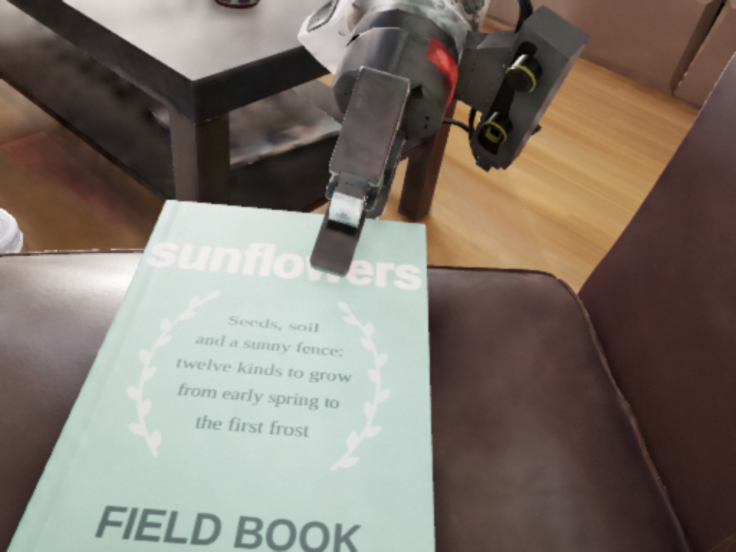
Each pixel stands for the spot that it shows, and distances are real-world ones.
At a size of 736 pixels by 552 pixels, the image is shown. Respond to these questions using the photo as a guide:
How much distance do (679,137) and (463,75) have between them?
1.51m

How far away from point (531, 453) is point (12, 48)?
1.21 metres

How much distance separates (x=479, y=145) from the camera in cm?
47.8

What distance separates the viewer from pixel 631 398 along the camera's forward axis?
0.41 m

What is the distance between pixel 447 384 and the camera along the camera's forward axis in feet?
1.17

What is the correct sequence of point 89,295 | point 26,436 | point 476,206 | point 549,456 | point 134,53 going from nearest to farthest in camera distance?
1. point 26,436
2. point 549,456
3. point 89,295
4. point 134,53
5. point 476,206

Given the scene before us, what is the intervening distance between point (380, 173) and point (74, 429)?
0.18 meters

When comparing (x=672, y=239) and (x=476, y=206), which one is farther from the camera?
(x=476, y=206)

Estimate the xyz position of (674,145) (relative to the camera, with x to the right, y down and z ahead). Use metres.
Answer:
(0.806, -0.342, 1.644)

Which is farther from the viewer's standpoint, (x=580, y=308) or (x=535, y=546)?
(x=580, y=308)

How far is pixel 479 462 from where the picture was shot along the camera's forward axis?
0.32 m

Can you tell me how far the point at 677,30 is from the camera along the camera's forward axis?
172.2 centimetres

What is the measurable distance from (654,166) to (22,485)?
1588 mm

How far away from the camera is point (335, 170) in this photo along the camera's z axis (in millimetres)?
319

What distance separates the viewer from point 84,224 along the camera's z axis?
1.13 meters

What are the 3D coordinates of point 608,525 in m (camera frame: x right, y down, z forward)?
(0.125, 0.129, 0.324)

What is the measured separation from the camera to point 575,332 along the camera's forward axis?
17.24 inches

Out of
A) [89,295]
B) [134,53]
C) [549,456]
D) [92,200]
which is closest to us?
[549,456]

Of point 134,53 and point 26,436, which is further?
point 134,53

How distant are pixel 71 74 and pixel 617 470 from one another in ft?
3.62

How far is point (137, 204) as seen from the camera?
1186 millimetres

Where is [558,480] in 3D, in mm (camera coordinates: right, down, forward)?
(101, 108, 330)

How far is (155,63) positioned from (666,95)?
1663mm
